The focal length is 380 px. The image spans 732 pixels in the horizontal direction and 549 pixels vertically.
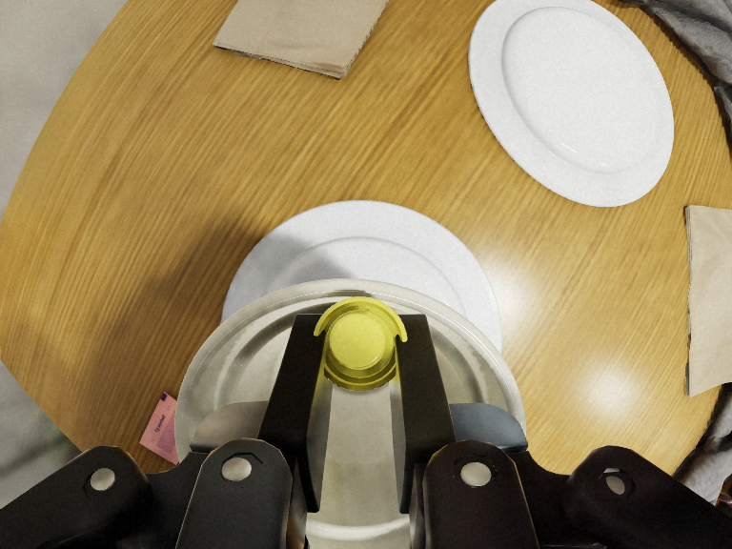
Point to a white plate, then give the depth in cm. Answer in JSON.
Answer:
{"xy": [555, 57], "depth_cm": 21.8}

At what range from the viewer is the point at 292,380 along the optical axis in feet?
0.20

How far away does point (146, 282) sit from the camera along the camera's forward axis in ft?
0.79

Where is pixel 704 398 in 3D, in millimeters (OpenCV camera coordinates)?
(316, 116, 240)

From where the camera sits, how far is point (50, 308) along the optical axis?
0.795 feet

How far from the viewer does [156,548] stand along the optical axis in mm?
35

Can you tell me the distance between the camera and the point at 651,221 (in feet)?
0.77

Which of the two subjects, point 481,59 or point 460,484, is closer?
point 460,484

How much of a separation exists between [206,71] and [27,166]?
0.646 ft

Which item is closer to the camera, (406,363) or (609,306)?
(406,363)

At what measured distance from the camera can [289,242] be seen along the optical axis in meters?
0.23

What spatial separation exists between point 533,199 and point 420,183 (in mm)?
78

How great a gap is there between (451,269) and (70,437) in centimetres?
35.4

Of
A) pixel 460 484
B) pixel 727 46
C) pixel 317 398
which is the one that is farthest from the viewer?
pixel 727 46

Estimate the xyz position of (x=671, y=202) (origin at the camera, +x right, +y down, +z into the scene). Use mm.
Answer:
(246, -58, 233)

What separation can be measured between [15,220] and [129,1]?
0.729 feet

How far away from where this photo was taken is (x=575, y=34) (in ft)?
0.71

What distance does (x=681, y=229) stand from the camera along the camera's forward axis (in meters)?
0.23
